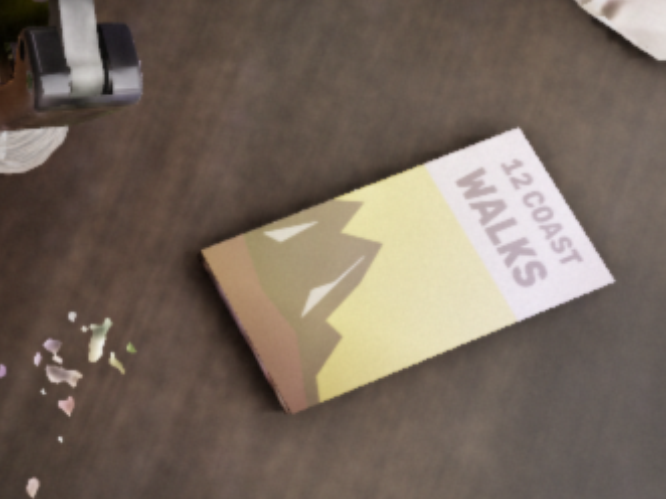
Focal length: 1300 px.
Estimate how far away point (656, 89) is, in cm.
69.3
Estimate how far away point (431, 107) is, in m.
0.681
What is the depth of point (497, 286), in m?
0.640
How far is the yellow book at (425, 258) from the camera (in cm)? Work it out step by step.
Actual size: about 17.6 cm
Edges: (241, 334), (564, 201)
Size in pixels = sqrt((564 - 241)^2 + (334 - 201)^2) = 349 px
Depth = focal length * actual size / size in pixels = 1300 * 17.6 / 349 = 65.6 cm
